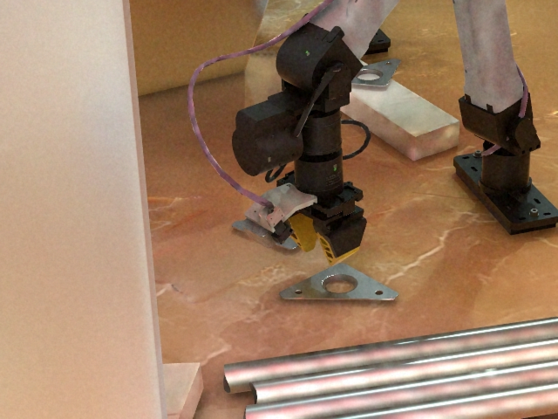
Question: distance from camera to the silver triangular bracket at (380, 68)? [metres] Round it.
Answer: 2.1

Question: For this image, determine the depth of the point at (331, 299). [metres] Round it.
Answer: 1.6

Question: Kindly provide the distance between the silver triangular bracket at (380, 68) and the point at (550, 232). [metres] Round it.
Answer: 0.5

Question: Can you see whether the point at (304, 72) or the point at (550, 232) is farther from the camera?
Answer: point at (550, 232)

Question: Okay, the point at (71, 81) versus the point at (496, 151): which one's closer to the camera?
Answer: point at (71, 81)

